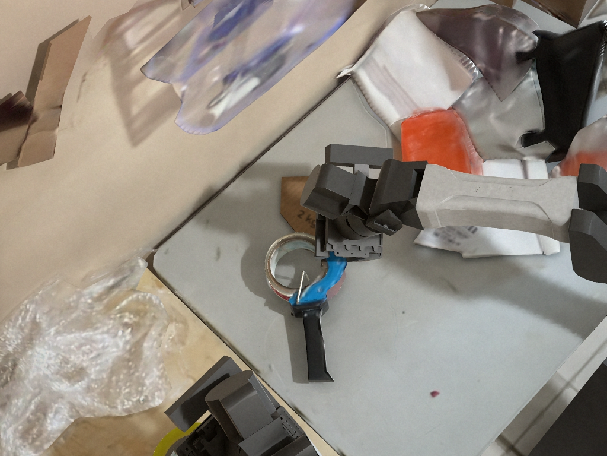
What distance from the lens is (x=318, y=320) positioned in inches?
55.28

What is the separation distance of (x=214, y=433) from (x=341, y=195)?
330 mm

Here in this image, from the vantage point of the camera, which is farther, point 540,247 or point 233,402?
point 540,247

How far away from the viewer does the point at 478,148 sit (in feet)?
5.099

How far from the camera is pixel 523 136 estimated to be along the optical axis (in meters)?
1.536

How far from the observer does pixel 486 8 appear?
1.602 m

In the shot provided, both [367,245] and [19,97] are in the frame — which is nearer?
[19,97]

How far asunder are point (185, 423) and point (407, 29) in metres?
0.832

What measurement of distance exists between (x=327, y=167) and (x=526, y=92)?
0.523 meters

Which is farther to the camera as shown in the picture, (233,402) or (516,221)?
(516,221)

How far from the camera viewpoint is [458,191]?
1134 mm

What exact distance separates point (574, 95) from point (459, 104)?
0.198 meters

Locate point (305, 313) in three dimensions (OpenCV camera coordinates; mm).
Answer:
(3, 124, 1409)

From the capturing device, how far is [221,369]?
1046 millimetres

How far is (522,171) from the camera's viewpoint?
61.25 inches

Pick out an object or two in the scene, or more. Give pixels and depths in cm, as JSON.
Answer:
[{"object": "clear bubble wrap sheet", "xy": [98, 342], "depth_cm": 139.1}, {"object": "blue tape dispenser", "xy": [304, 304], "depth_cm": 140.1}, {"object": "white packet", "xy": [420, 73], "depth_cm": 156.9}]

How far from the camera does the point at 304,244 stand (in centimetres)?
145.3

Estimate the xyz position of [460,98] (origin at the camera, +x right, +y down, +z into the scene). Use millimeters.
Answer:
(254, -209, 1566)
